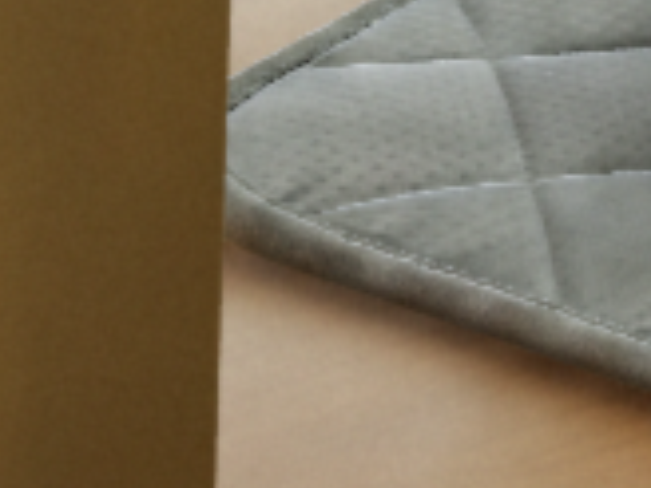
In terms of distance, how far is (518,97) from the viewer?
4.620 feet

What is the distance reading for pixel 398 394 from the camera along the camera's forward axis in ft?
4.365

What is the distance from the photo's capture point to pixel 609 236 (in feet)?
4.452

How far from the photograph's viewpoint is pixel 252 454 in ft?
4.308

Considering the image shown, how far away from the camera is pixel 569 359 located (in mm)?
1332

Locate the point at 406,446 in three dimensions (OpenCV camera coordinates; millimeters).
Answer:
(14, 35, 1314)

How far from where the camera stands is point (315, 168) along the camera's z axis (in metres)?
1.383

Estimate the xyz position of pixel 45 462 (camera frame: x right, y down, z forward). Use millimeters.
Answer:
(-36, 28, 957)

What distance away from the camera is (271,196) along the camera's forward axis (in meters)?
1.378

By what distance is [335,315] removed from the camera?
135.7 centimetres

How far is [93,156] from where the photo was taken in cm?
93.5
